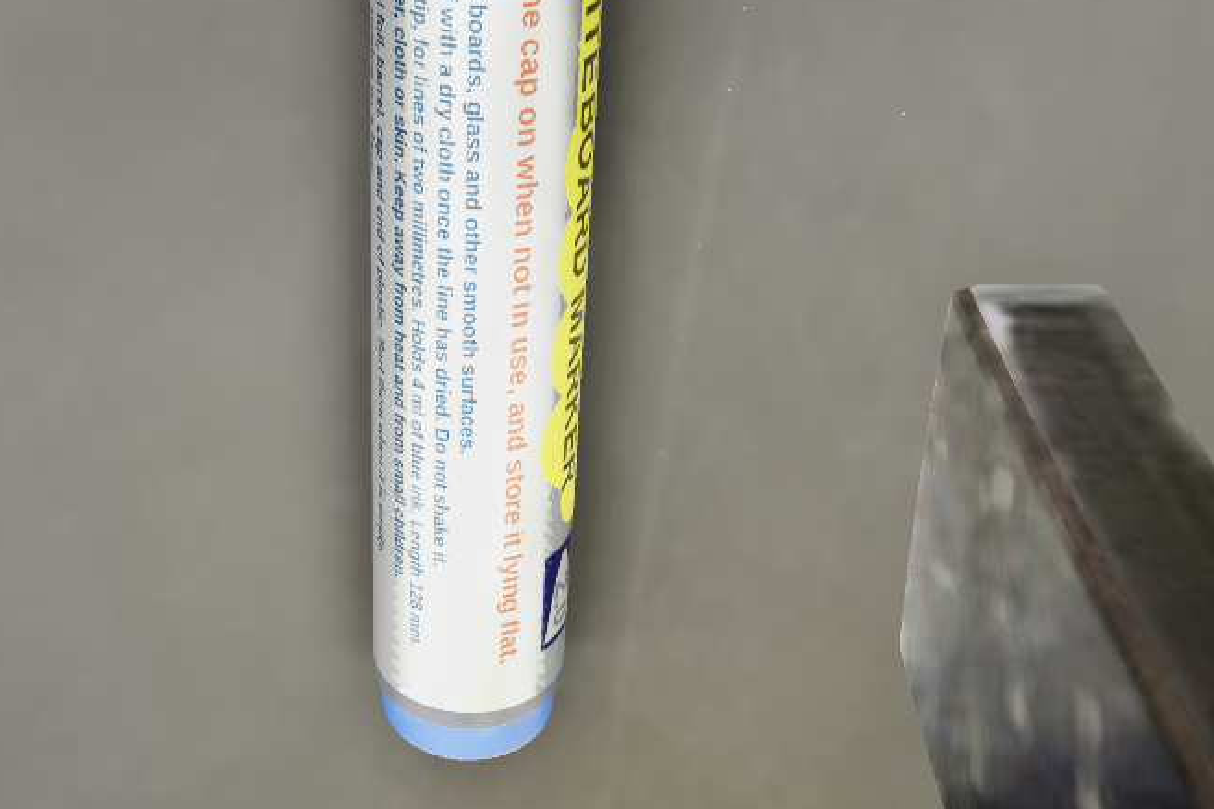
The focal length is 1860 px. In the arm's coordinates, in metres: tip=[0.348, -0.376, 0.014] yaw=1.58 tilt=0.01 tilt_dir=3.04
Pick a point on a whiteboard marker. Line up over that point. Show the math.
Whiteboard marker: at (466, 174)
Going straight down, the gripper lands at: (417, 30)
Error right in the image ≈ 0.003 m
Error up in the image ≈ -0.011 m
Image right, in the arm's axes = (cos(yaw), sin(yaw)) = (cos(1.58), sin(1.58)) = (-0.009, 1.000)
Image up, in the arm's axes = (-sin(yaw), cos(yaw)) = (-1.000, -0.009)
Move = error right * image right + error up * image up = 0.003 * (-0.009, 1.000) + (-0.011) * (-1.000, -0.009) = (0.011, 0.003) m
Goal = tip + move = (0.348, -0.376) + (0.011, 0.003) = (0.359, -0.373) m
Length of the move = sqrt(0.011^2 + 0.003^2) = 0.011 m
Lined up before moving (within 0.02 m)? 0.011 < 0.02, so yes
